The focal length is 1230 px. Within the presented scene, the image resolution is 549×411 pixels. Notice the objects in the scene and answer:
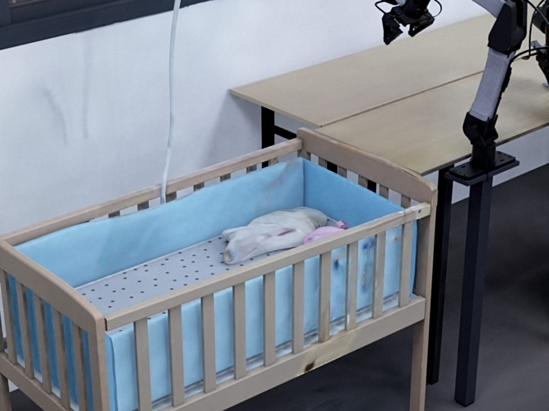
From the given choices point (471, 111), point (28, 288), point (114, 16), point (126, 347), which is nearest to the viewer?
point (126, 347)

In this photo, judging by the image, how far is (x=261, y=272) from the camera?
2.842 m

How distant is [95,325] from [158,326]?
20.8 centimetres

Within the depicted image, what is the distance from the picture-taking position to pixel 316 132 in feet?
11.409

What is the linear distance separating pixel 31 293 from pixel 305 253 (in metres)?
0.650

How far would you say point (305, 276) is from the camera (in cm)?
300.2

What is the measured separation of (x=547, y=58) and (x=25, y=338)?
71.43 inches

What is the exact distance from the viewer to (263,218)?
3382mm

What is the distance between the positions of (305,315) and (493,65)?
788mm

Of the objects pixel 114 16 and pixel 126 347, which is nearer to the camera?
pixel 126 347

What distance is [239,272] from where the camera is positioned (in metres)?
2.798

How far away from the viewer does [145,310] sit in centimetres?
264.7

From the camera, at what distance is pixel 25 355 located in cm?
293.1

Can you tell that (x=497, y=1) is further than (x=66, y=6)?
No

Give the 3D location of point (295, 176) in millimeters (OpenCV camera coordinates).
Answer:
(59, -82, 3477)

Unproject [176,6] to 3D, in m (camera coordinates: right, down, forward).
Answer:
(-0.229, -0.466, 2.865)

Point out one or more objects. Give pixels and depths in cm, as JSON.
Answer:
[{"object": "window", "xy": [62, 28], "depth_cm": 333.0}, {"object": "wooden crib", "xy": [70, 305], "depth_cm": 264.2}, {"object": "cream cloth", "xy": [274, 229], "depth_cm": 330.9}]

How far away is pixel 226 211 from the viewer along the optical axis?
3.350m
